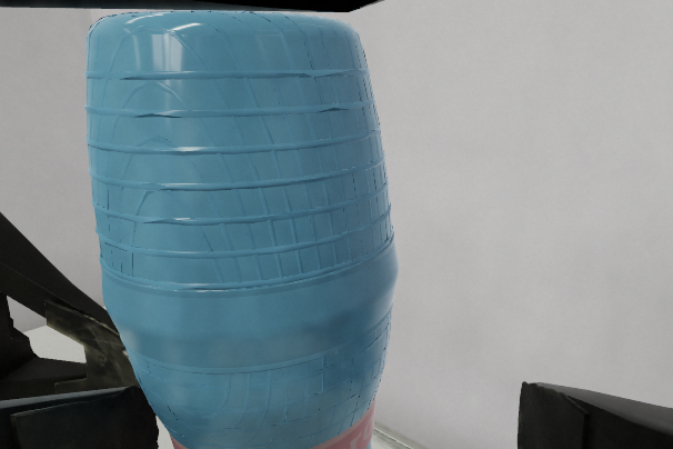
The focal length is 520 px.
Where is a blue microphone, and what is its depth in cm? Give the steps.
Pixel: (297, 329)
Endpoints: (102, 289), (397, 256)
Apparent span = sqrt((397 - 102)^2 + (289 - 256)^2) = 297 px
Physical span: about 4.1 cm
Distance = focal length * physical span / apparent span = 520 * 4.1 / 297 = 7.2 cm
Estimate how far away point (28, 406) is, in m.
0.07
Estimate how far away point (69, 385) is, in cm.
15.7
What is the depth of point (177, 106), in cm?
5.9
